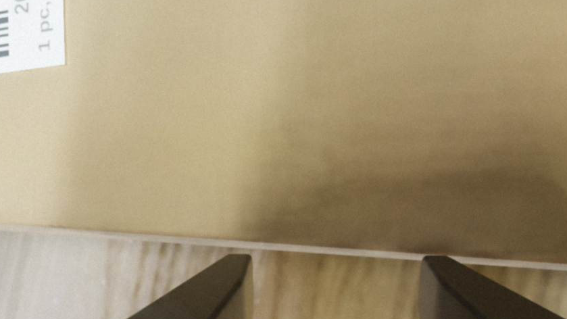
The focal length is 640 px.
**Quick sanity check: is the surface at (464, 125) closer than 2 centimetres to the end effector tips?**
No.

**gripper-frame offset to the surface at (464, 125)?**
2.5 centimetres right; 2.3 centimetres up; 2.1 centimetres forward.

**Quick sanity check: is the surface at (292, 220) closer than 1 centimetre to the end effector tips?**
No.

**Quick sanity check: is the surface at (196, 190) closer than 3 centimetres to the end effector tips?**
No.

